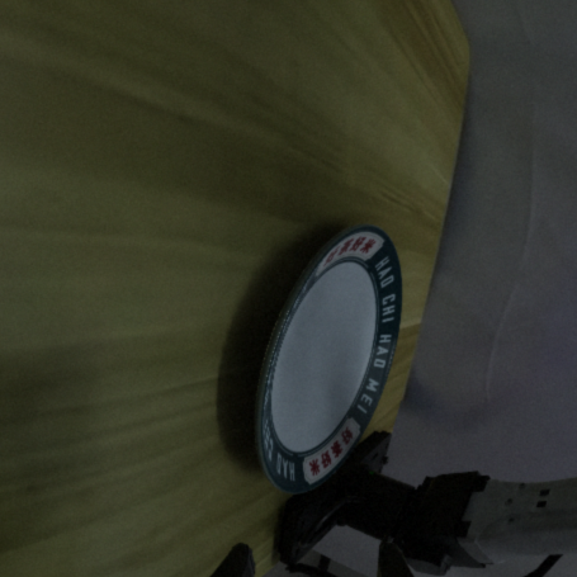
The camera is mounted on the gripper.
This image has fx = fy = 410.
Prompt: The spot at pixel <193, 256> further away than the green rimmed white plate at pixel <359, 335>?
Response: no

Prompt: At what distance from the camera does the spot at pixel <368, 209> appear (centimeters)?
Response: 30.0

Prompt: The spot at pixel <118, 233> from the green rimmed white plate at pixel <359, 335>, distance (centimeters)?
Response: 21.8

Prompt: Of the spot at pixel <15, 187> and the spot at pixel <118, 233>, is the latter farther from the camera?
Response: yes

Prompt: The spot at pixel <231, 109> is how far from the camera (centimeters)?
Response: 16.7

